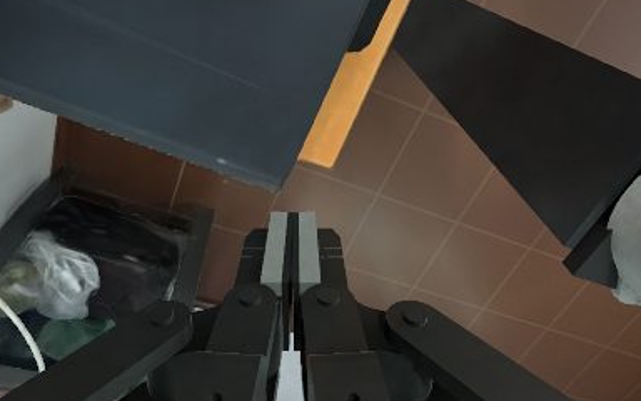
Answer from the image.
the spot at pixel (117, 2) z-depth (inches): 7.9
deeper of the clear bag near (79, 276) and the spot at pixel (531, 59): clear bag near (79, 276)
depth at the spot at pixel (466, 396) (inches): 3.4
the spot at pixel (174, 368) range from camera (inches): 3.8
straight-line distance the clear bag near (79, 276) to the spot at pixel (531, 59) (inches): 36.5
